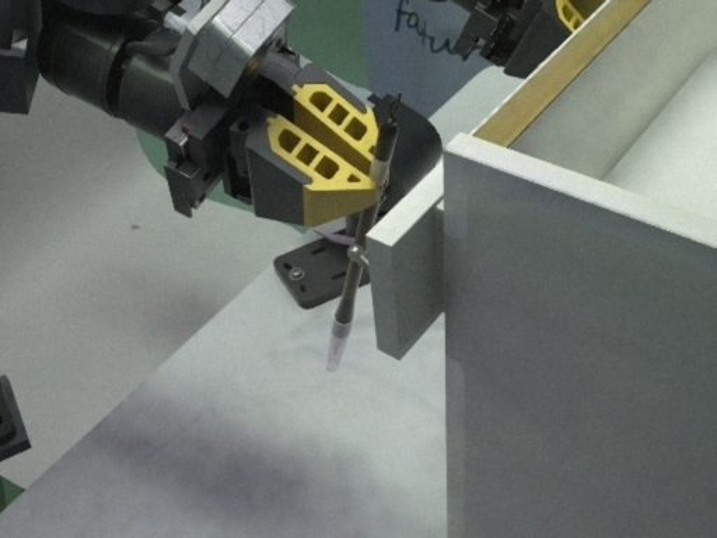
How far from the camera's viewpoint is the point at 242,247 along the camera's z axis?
4.289 feet

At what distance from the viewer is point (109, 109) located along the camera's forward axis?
1.622 feet

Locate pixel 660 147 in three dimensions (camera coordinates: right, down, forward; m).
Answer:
(0.140, -0.056, 0.423)

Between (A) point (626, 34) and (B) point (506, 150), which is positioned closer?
(B) point (506, 150)

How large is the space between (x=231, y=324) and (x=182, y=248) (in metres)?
0.548

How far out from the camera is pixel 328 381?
2.502 feet

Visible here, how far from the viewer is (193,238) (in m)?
1.352

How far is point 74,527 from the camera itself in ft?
2.239

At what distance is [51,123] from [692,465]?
116.6 centimetres

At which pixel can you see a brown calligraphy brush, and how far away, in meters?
[385, 147], 0.433 meters

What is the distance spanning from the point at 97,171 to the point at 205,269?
254mm

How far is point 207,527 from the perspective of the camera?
67.3 cm

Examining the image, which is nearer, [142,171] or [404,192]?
[404,192]

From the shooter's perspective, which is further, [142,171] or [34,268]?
[142,171]

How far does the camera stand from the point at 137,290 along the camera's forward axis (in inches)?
50.94

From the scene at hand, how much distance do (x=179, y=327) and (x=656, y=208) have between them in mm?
1000

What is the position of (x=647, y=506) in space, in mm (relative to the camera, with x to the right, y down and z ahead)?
(114, 93, 359)

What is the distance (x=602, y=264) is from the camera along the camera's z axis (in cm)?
29.3
